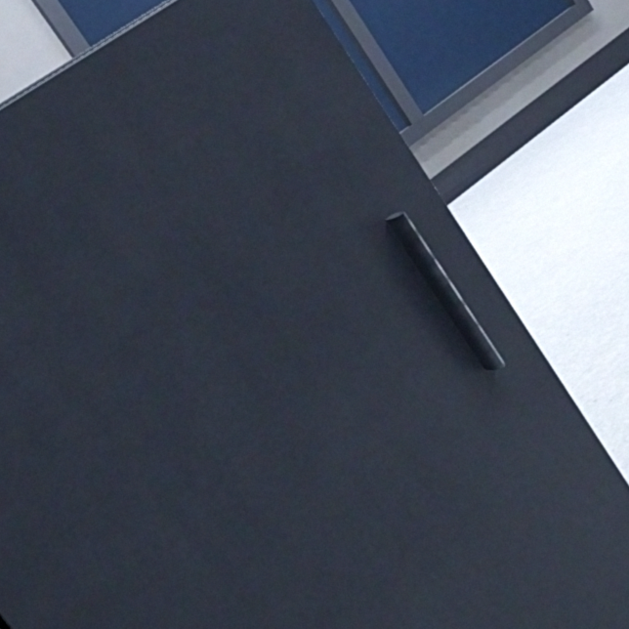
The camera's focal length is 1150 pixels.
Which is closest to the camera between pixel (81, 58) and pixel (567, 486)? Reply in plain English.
Pixel (81, 58) sits closer.
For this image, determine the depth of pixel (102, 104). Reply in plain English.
79.0 cm, roughly.
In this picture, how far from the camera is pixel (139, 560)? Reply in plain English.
Somewhere near 79.2 cm.
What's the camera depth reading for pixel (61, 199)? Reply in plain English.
Somewhere near 77.9 cm.
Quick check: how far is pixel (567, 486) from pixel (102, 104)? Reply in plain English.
Around 46.1 cm.
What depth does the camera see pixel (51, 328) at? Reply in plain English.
It's 77.5 cm away.
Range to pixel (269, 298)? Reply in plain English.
Close to 82.8 cm.
